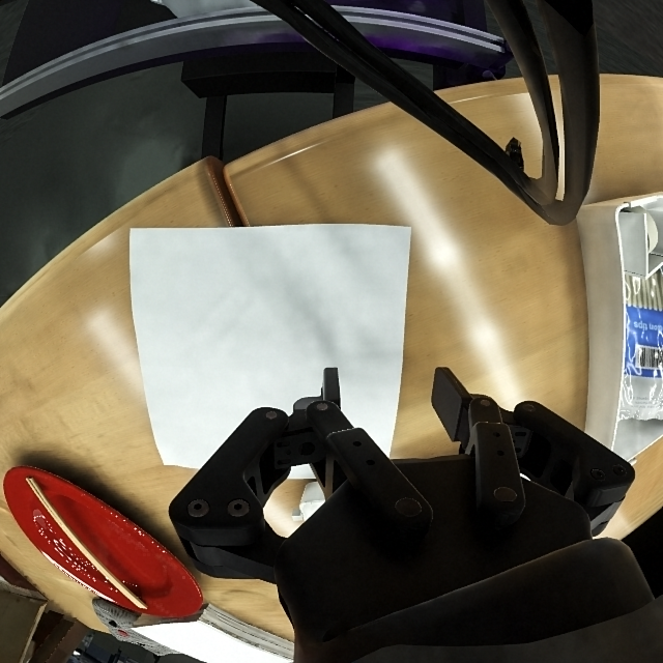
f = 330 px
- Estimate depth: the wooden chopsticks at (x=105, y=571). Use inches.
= 9.3
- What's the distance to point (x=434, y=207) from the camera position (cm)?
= 16.3
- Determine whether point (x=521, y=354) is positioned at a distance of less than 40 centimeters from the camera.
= Yes.
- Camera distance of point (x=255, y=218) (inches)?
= 6.4
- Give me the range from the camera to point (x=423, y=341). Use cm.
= 18.7
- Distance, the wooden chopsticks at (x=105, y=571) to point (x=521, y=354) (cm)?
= 45.2
